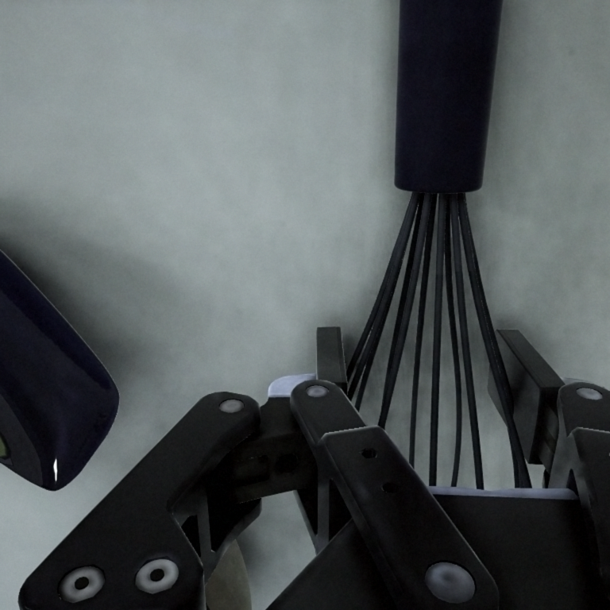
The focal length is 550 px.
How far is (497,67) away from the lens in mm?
143

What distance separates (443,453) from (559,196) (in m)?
0.088

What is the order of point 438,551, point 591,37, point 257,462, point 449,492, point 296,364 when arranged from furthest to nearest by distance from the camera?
point 296,364, point 591,37, point 257,462, point 449,492, point 438,551

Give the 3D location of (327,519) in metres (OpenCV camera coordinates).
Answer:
(0.004, 0.039, 0.100)

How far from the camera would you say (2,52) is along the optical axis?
5.66 inches

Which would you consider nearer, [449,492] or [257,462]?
[449,492]

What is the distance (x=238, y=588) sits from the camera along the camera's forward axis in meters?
0.166

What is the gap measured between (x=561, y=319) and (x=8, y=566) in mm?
210

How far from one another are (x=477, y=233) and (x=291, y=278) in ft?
0.181

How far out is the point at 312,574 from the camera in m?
0.078

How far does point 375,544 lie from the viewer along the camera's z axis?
7.6 cm

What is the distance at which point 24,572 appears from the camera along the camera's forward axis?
203 millimetres

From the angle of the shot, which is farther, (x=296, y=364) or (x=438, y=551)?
(x=296, y=364)

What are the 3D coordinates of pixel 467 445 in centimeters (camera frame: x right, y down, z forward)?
(5.3, 4.6, 18.2)

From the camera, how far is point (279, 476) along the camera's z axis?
11.9 cm

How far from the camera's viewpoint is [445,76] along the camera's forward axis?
0.117 m

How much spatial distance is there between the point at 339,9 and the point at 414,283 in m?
0.072
